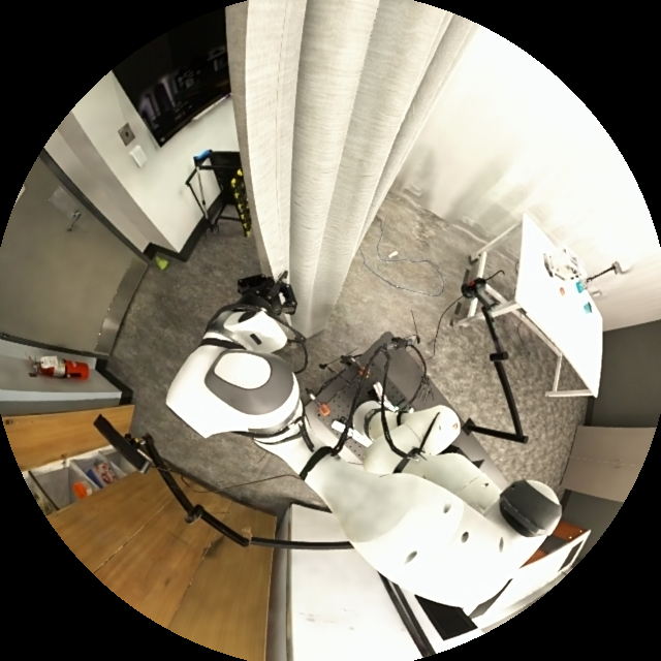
| est. distance the spot at pixel (457, 145) to the fire extinguisher at (79, 368) | 323 centimetres |
| distance from camera to the fire extinguisher at (79, 368) | 89 centimetres |
| the spot at pixel (457, 145) depth estimate | 129 centimetres |
| nearer the camera, the spot at pixel (164, 139) or the spot at pixel (166, 241) | the spot at pixel (164, 139) |
